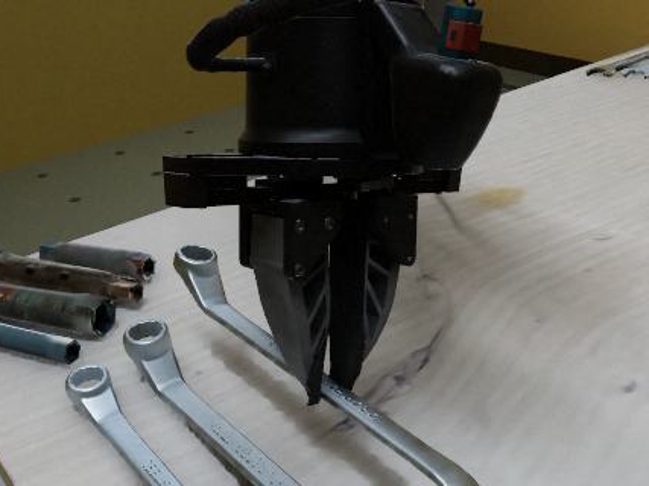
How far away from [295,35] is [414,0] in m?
0.050

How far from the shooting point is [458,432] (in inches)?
15.09

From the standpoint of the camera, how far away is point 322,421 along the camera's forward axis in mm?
397

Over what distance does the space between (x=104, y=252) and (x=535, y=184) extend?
34.0 cm

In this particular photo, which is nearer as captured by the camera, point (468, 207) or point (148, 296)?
point (148, 296)

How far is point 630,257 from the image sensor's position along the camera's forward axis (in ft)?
1.710

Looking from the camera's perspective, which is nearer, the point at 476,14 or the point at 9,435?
the point at 476,14

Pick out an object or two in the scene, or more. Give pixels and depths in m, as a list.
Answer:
- grey long tube spanner (11,298): 0.491 m
- silver ring wrench (423,453): 0.307 m
- rusty open end wrench (625,63): 0.903 m

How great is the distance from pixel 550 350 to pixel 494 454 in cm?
9.2

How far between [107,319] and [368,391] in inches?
6.95

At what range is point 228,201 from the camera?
0.300m

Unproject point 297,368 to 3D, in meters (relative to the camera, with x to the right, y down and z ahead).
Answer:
(-0.012, 0.054, 0.337)

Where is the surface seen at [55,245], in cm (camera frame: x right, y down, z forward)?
(-19.0, 0.2, 55.8)

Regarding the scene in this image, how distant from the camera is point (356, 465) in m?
0.368

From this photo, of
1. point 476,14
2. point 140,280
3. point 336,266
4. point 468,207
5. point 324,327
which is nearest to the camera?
point 476,14

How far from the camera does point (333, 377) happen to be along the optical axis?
35.5cm

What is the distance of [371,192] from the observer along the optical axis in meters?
0.340

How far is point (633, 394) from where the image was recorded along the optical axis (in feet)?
1.309
